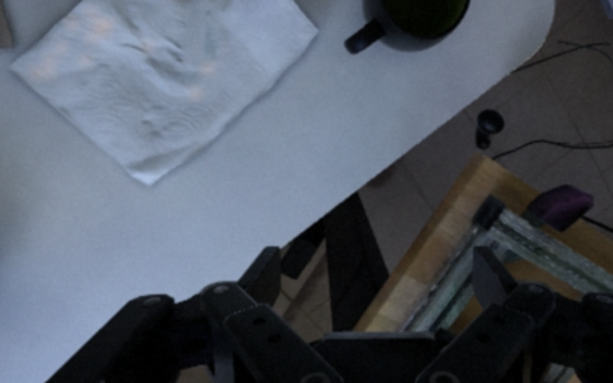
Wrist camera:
Between the surface at (295, 95) and the surface at (606, 41), the one closer to the camera is the surface at (295, 95).
The depth of the white paper towel at (184, 42) is 43.1 cm.
Checking the surface at (517, 63) against the surface at (143, 290), the farther from the camera turns out to be the surface at (143, 290).
Given the surface at (382, 214) and the black mug at (403, 15), the farther one from the lens is the surface at (382, 214).
The distance from the camera to the surface at (125, 203) is 49.6 cm.
